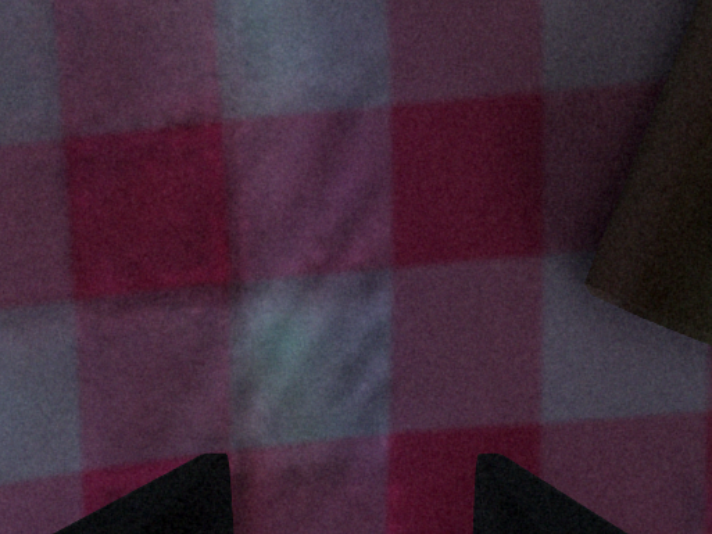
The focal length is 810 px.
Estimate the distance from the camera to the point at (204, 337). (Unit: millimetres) 151 millimetres.
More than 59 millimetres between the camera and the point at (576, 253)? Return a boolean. True
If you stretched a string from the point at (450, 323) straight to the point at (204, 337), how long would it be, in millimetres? 45 millimetres.
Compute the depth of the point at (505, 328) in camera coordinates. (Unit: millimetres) 148 millimetres.
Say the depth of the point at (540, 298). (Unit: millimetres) 147 millimetres.
